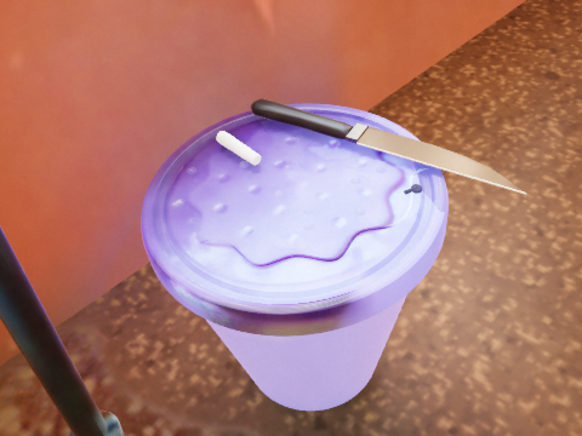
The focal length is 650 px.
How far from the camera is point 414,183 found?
1.587ft

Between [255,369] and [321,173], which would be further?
[255,369]

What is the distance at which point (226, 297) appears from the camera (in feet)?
1.39

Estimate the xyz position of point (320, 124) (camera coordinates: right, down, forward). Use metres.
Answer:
(0.024, -0.076, 0.524)

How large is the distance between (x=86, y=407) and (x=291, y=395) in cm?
27.1

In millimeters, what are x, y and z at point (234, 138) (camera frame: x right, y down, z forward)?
(-45, -64, 525)

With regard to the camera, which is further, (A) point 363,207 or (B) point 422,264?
(A) point 363,207

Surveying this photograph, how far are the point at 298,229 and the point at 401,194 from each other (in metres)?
0.08

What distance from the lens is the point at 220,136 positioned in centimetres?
52.9

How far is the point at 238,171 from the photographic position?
517 mm

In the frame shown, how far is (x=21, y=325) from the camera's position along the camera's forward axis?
0.888 feet

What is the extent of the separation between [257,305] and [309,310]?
0.111 feet

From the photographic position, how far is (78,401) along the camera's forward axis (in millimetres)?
319

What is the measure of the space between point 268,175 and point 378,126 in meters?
0.10

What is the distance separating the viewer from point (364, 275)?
42.9 centimetres

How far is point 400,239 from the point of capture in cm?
44.6

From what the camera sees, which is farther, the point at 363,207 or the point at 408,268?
the point at 363,207
